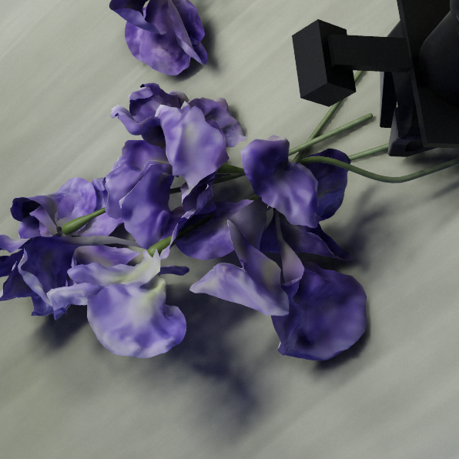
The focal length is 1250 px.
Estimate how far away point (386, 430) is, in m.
0.806
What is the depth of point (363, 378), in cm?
82.4
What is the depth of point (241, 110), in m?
0.938
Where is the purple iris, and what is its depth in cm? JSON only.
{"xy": [158, 116], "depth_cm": 85.3}
